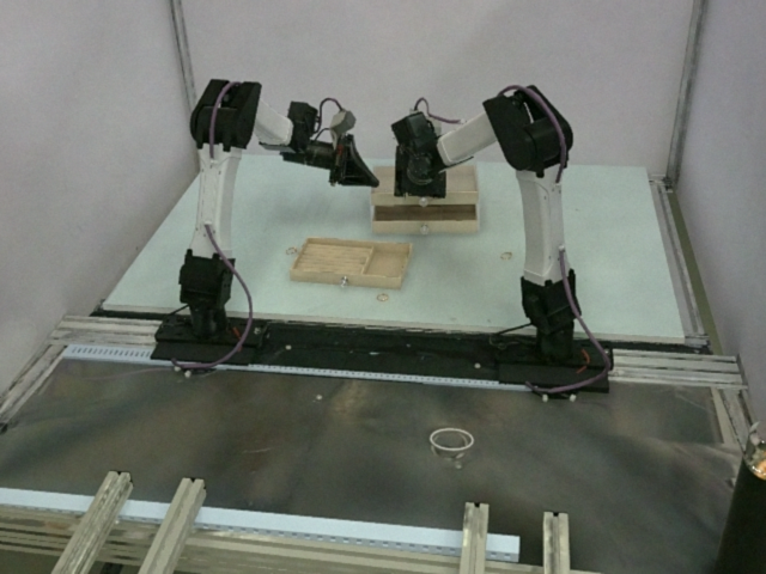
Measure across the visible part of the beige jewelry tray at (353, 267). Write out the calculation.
Real span ≈ 23.8 cm
Edges: (294, 260), (407, 267)
Span in pixels = √((407 − 294)² + (267 − 260)²) = 113 px
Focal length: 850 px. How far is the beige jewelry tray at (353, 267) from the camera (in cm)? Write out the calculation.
Distance from the camera = focal length × real span ÷ span in pixels = 850 × 23.8 ÷ 113 = 179.0 cm
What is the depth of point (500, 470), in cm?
125.9
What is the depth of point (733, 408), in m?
1.352
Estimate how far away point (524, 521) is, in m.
1.177
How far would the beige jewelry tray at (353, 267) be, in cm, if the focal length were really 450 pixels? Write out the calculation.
Distance from the camera = focal length × real span ÷ span in pixels = 450 × 23.8 ÷ 113 = 94.8 cm
